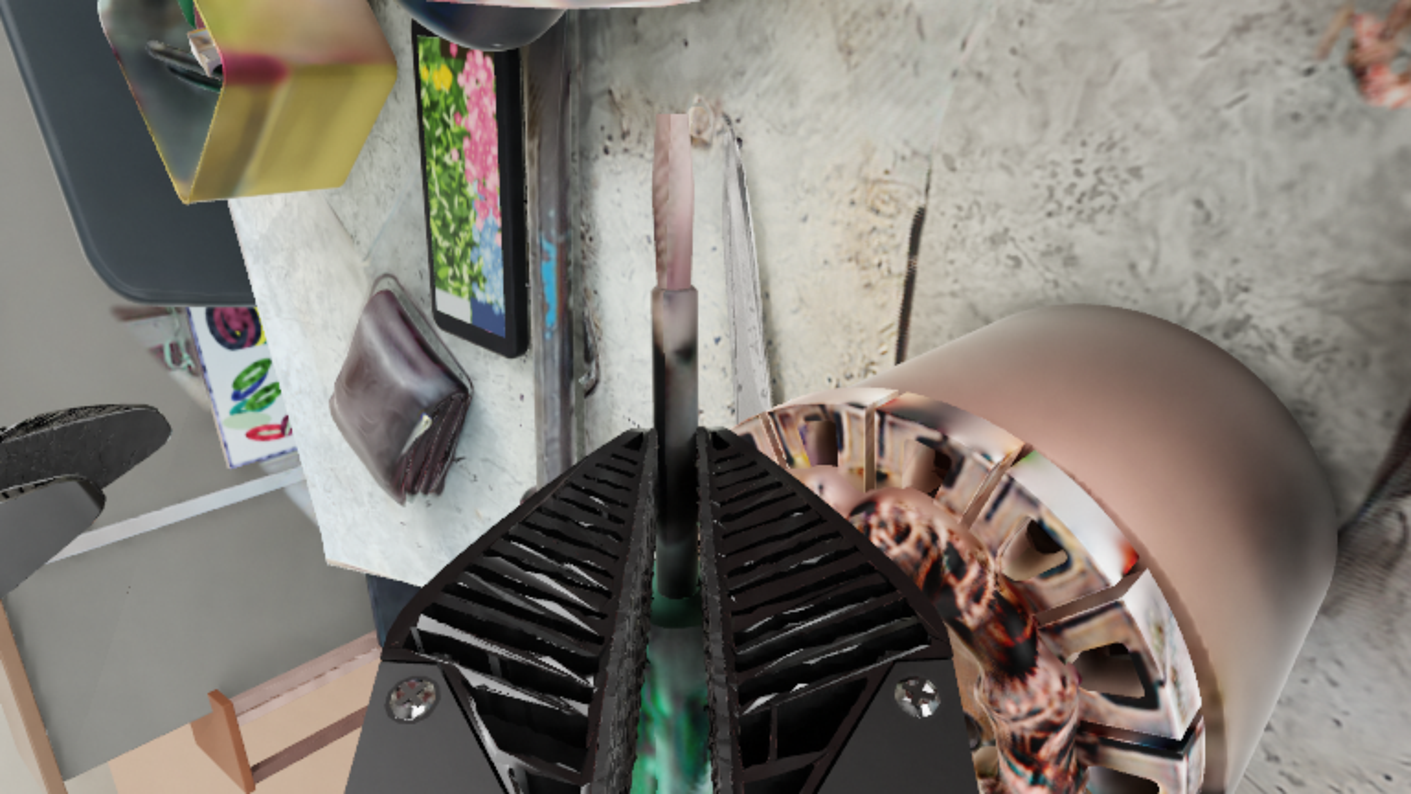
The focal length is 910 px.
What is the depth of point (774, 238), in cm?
35.0
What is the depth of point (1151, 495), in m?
0.18
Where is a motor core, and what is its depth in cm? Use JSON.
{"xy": [1145, 385], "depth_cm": 21.9}
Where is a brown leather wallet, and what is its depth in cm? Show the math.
Location: (412, 418)
Endpoints: (351, 344), (446, 466)
Size in the image = √((446 − 351)² + (466 − 344)²) = 155 px
True size ≈ 9.4 cm
Distance = focal length × true size ÷ size in the image = 910 × 9.4 ÷ 155 = 55.2 cm
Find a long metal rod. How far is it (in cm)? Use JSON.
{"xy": [552, 90], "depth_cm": 39.3}
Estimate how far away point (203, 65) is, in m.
0.51
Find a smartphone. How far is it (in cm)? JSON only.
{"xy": [465, 278], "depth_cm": 48.3}
